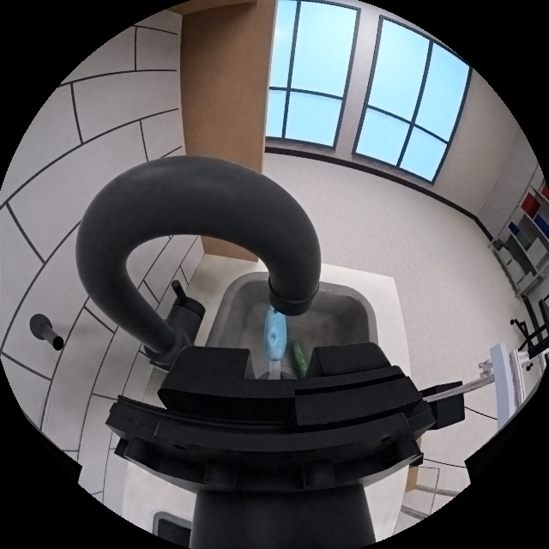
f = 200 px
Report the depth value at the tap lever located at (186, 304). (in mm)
Roughly 161 millimeters.
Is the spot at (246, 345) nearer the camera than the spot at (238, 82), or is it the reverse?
The spot at (238, 82), by the look of it.
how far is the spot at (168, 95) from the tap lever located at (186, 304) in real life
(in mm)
Just about 180 millimeters.
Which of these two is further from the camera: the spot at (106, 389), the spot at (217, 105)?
The spot at (217, 105) is more distant.
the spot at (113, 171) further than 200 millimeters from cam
no
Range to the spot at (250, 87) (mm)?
I'd say 103 millimeters.
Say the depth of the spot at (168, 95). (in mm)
The spot at (168, 95) sits about 93 millimeters away.
